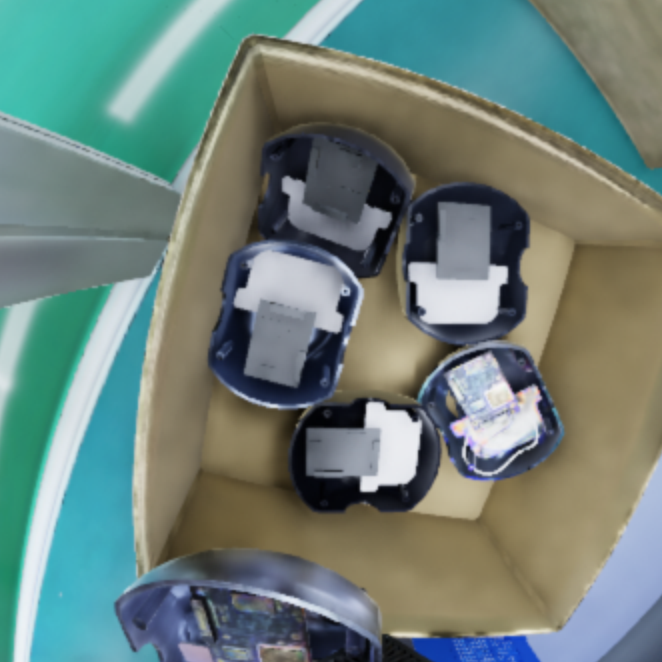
The spot at x=55, y=519 or the black rounded housing @ x=441, y=285, farther from camera?
Answer: The spot at x=55, y=519.
Which is nearer to the camera, would you say: the spot at x=35, y=539 or the spot at x=1, y=99?
Answer: The spot at x=1, y=99.
The black rounded housing @ x=441, y=285 and the spot at x=469, y=45: distance?
Answer: Approx. 21.3 centimetres.
Find the distance between the spot at x=469, y=45 and the camera.
Answer: Approx. 28.8 centimetres.
